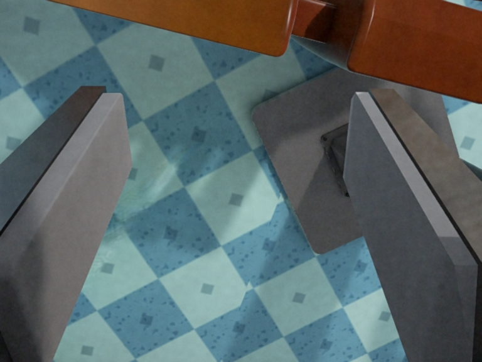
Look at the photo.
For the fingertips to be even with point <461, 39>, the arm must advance 7.7 centimeters.
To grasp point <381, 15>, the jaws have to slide right.
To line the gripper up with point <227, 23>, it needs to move 0.4 centimeters left.
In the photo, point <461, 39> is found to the right of the gripper.
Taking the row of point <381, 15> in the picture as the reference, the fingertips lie below it.
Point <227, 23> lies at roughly 13.7 centimeters from the camera.
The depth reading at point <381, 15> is 14.1 centimeters.
